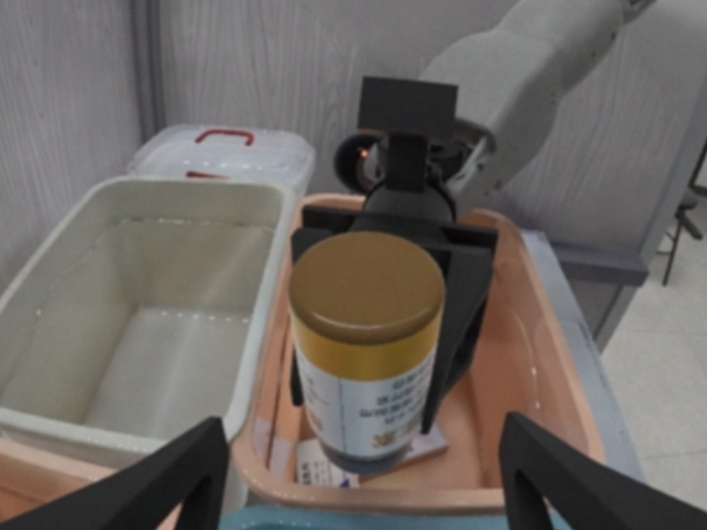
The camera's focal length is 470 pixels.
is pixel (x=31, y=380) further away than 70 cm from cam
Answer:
no
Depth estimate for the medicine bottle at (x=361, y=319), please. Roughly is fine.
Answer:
13 cm
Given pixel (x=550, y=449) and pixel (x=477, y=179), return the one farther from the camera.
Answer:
pixel (x=477, y=179)
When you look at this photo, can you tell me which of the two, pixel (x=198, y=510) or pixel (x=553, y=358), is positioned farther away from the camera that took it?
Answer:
pixel (x=553, y=358)
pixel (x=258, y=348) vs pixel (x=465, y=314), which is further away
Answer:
pixel (x=258, y=348)
